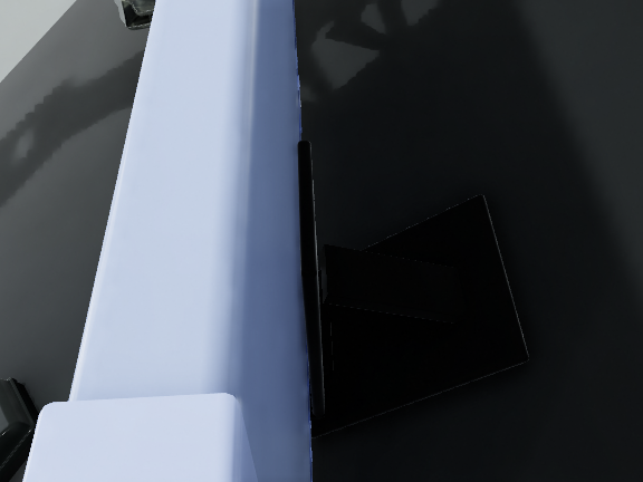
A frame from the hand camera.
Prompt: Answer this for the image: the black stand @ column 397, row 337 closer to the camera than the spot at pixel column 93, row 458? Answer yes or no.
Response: no

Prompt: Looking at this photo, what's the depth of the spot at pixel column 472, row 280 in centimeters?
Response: 24.5 cm

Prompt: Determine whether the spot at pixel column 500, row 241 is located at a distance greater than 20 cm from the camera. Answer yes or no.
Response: yes

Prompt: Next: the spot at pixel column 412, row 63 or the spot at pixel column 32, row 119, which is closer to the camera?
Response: the spot at pixel column 412, row 63

